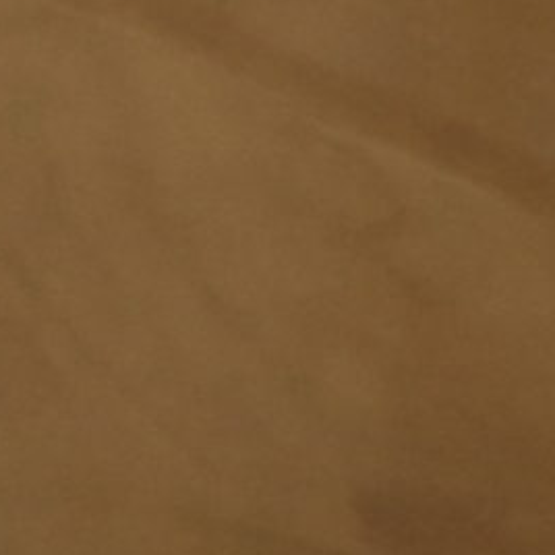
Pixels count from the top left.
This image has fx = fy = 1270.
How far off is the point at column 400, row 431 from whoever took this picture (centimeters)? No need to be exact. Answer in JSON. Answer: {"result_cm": 24}
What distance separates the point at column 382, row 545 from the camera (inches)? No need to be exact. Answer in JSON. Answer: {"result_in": 9}
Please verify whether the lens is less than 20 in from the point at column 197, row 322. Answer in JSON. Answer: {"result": true}
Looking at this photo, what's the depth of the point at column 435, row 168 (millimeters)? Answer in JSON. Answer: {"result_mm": 235}
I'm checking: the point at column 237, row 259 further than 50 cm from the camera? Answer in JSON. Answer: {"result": false}
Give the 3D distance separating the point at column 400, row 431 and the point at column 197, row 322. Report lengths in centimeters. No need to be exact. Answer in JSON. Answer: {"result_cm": 4}
